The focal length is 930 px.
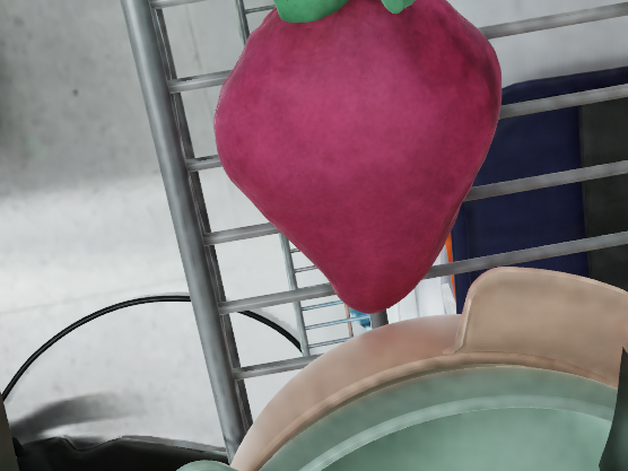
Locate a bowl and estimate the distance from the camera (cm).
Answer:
[495,314], 19.2 cm

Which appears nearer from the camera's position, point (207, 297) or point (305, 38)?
point (305, 38)

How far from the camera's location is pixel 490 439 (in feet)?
0.78

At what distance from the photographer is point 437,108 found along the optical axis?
7.30 inches

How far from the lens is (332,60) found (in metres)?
0.19

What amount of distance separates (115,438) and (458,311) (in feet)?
1.88

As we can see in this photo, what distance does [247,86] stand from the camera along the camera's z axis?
0.20 m

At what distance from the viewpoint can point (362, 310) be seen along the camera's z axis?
0.22 metres

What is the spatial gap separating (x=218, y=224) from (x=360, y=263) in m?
0.81

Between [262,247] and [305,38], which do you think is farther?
[262,247]

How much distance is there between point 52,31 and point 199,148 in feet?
0.60

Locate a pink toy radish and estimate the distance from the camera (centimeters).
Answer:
[350, 134], 18.6 centimeters

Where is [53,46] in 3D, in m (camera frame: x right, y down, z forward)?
(-0.260, -0.188, 0.940)

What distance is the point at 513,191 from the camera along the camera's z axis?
0.783 ft

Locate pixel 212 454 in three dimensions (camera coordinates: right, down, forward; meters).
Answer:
(-0.118, 0.255, 1.079)

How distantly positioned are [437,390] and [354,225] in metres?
0.04

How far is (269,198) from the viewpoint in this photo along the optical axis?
0.20m

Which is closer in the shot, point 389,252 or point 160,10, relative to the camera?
point 389,252

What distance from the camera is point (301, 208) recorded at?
0.646 feet
